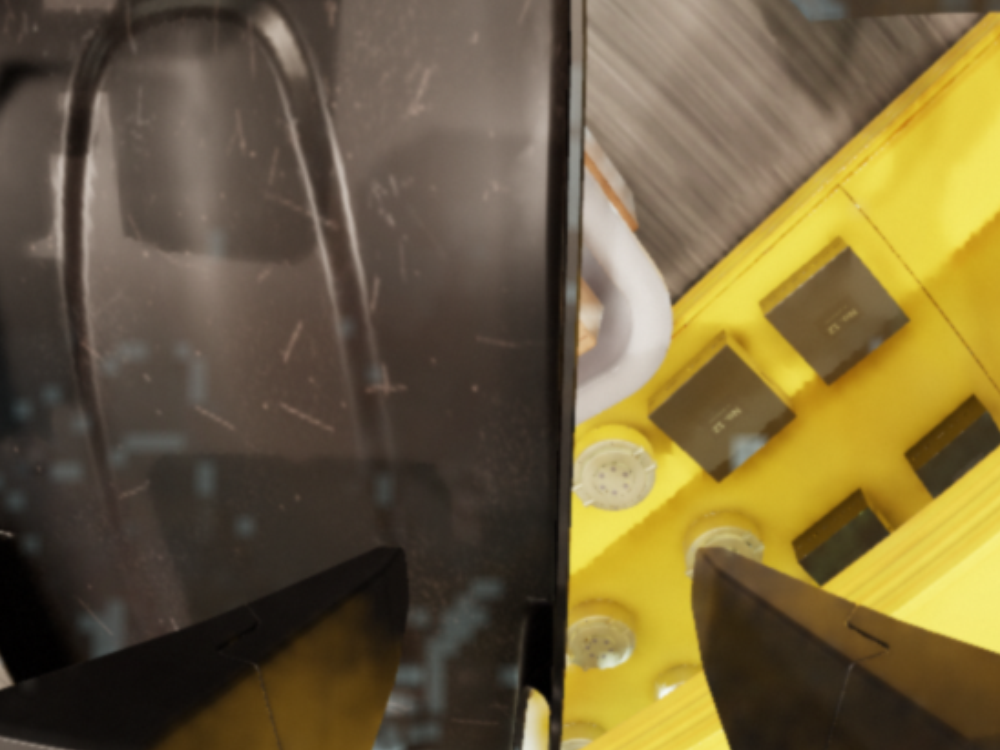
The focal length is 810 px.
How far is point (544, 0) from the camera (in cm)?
10.2
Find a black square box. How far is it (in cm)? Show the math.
Position in the image: (707, 407)
Endpoints: (681, 366), (758, 450)
Size in the image = √((758 − 681)² + (450 − 366)²) = 114 px
Real size ≈ 12.5 cm
Distance = focal length × real size ÷ size in the image = 810 × 12.5 ÷ 114 = 88.8 cm
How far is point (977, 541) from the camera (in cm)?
33.3
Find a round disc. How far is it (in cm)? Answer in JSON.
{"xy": [612, 626], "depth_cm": 98.7}
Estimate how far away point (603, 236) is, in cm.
49.3
